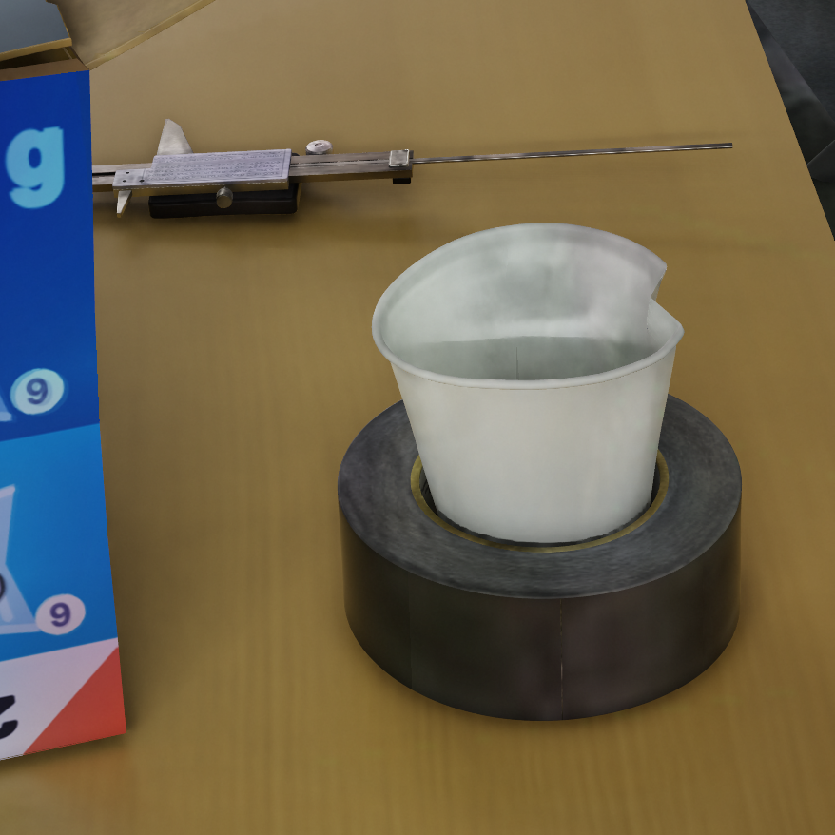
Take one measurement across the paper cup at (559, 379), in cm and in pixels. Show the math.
Actual size ≈ 8.4 cm
Endpoints: (409, 420), (676, 348)
Size in the image = √((676 - 409)² + (420 - 348)²) = 277 px
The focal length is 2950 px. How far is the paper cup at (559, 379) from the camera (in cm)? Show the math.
Distance from the camera = focal length × actual size / size in the image = 2950 × 8.4 / 277 = 89.5 cm
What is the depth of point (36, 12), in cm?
77.1
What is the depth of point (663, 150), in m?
1.148
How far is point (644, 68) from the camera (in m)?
1.254
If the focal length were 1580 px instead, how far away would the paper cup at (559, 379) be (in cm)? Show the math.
Distance from the camera = focal length × actual size / size in the image = 1580 × 8.4 / 277 = 47.9 cm
